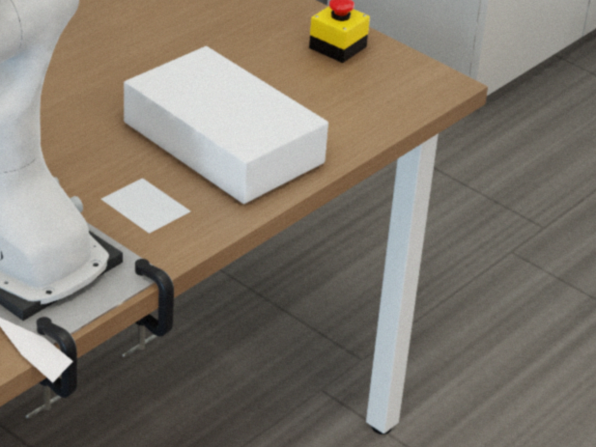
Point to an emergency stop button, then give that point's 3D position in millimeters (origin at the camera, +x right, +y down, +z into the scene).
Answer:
(349, 37), at (80, -291, 2617)

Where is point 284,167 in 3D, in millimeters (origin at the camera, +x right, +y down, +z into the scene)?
(-19, -78, 2345)

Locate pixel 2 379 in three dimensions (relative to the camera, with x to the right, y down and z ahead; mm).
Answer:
(-356, 188, 2018)

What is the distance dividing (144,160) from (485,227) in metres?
1.315

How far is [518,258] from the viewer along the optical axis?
3476 millimetres

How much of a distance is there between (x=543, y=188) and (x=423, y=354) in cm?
63.9

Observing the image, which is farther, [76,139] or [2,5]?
[76,139]

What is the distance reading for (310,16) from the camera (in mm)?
2747

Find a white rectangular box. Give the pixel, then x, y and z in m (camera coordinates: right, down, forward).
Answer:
(266, 133), at (-0.044, -0.125, 2.334)

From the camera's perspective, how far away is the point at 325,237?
3492mm

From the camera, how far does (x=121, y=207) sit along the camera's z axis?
90.77 inches

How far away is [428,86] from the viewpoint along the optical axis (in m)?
2.601

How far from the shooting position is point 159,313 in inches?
86.08

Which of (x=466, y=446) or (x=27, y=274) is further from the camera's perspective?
(x=466, y=446)

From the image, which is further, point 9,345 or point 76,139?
point 76,139

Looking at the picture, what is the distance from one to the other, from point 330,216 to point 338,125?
3.476 ft

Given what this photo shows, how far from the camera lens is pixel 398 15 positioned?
3.881 meters

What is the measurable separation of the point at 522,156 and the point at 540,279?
43.7cm

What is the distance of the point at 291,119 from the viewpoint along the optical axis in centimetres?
236.7
